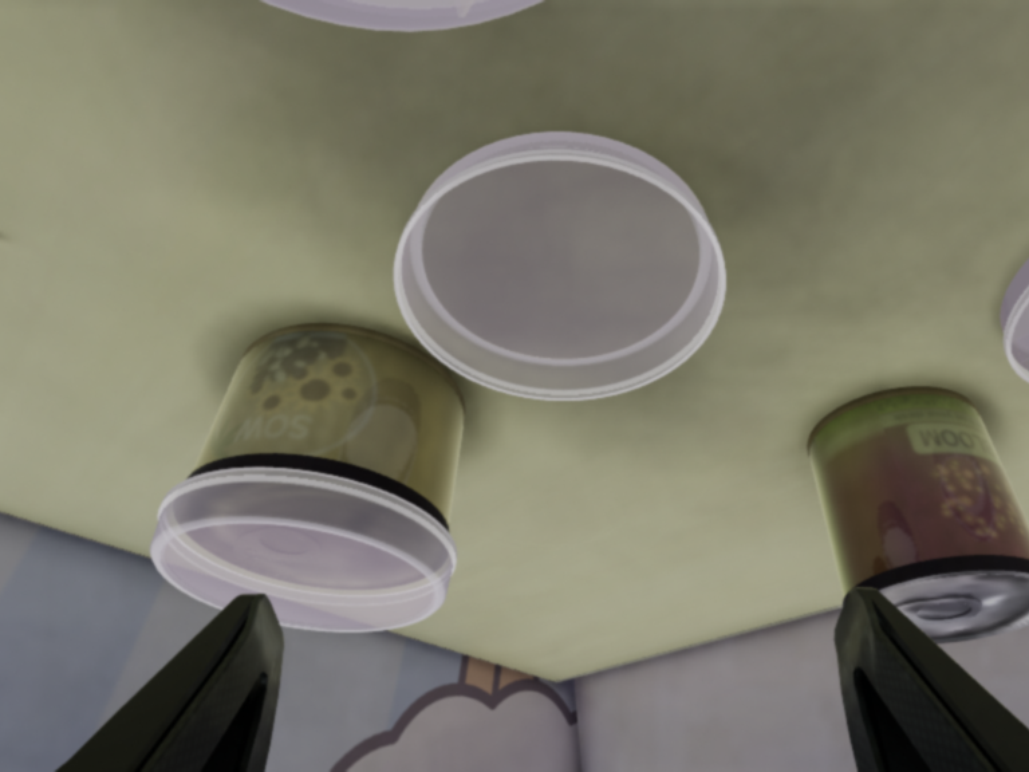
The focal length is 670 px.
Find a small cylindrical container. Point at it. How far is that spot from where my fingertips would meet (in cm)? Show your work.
Where the fingertips would meet: pixel (563, 626), depth ≈ 11.3 cm
Small cylindrical container: pixel (915, 459), depth ≈ 19.7 cm
Forward = object depth − fingertip depth = 19.7 − 11.3 = 8.4 cm
Right of the fingertips ≈ 10.5 cm
Down from the fingertips ≈ -1.9 cm
Straight-line distance = √(forward² + right² + down²) = √(8.4² + 10.5² + (-1.9)²) = 13.6 cm
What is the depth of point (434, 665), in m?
0.426
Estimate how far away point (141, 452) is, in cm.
26.0
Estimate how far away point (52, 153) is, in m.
0.157
